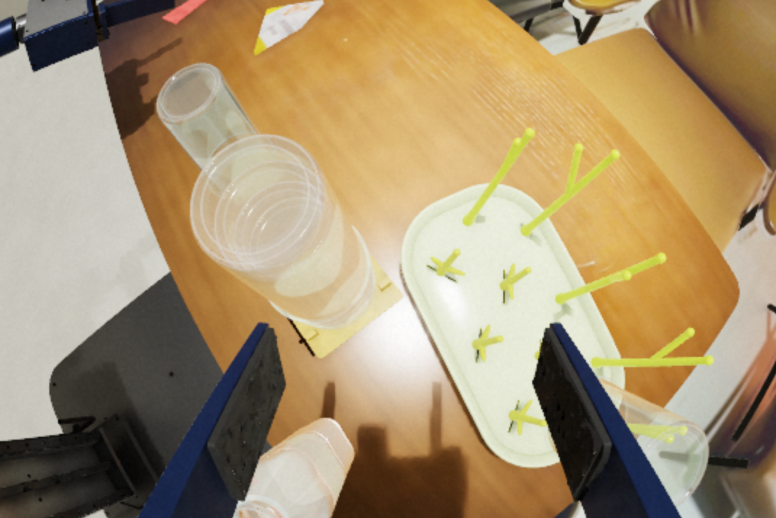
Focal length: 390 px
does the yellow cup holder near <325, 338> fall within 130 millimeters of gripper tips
no
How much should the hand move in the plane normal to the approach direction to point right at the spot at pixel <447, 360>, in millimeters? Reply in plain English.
The in-plane displacement from the gripper axis to the spot at pixel <447, 360> amounts to 36 millimeters to the right and 152 millimeters down.
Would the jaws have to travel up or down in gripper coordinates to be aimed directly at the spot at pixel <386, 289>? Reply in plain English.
For pointing at the spot at pixel <386, 289>, the required vertical shift in the end effector's frame is down.
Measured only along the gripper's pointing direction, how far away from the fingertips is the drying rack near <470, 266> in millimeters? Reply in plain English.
About 251 millimeters along the axis.
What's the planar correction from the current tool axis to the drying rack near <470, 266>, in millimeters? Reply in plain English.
The gripper should go 62 millimeters to the right and 84 millimeters down.
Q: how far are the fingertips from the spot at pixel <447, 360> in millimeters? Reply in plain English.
Something like 244 millimeters.
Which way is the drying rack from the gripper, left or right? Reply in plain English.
That's right.
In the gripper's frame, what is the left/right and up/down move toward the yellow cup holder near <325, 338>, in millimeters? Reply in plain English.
The alignment correction needed for the yellow cup holder near <325, 338> in the gripper frame is 85 millimeters to the left and 150 millimeters down.
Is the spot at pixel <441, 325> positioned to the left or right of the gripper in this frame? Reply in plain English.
Easy: right.
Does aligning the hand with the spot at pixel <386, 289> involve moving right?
no
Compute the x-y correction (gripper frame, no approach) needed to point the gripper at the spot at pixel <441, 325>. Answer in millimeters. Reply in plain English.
The sideways and vertical offset from the gripper's axis to the spot at pixel <441, 325> is 32 millimeters to the right and 132 millimeters down.
